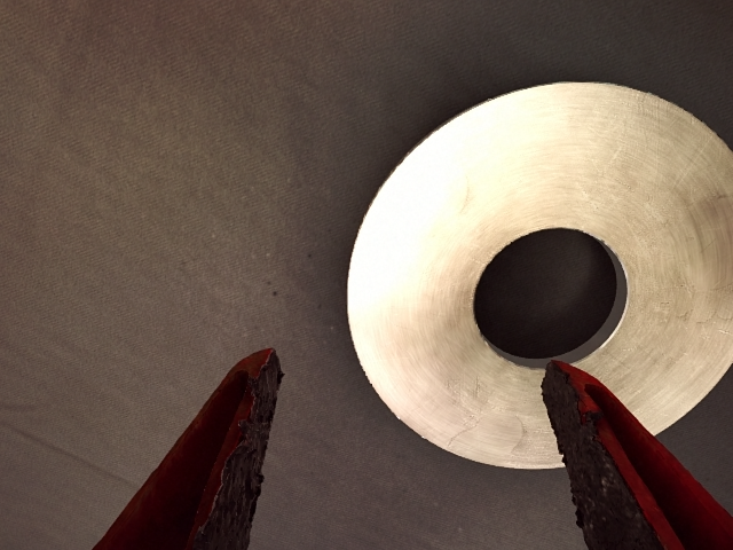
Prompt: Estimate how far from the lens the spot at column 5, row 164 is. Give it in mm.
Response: Around 177mm

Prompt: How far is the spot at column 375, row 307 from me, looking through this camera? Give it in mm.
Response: Around 153mm

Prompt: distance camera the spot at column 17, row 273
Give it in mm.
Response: Around 191mm

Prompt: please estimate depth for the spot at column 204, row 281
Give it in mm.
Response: Around 190mm

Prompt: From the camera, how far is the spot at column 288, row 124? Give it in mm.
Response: Around 169mm

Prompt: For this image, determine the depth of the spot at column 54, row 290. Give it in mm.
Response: Around 193mm

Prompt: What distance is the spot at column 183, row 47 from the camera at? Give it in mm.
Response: Around 162mm

